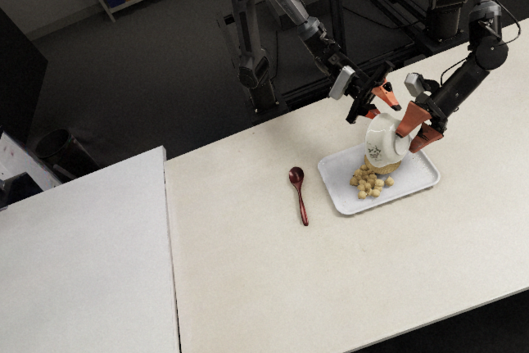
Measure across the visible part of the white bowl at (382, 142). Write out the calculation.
Physical span ≈ 11.2 cm
Edges: (371, 163), (399, 120)
Span in the image = √((399 − 371)² + (163 − 120)²) = 51 px
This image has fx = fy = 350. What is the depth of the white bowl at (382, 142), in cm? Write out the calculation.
Depth = focal length × physical span ÷ span in the image = 350 × 11.2 ÷ 51 = 76.9 cm
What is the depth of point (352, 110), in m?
0.82
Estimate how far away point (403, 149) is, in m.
0.77
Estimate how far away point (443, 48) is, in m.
1.07
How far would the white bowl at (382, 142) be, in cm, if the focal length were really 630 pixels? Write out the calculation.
Depth = focal length × physical span ÷ span in the image = 630 × 11.2 ÷ 51 = 138.4 cm
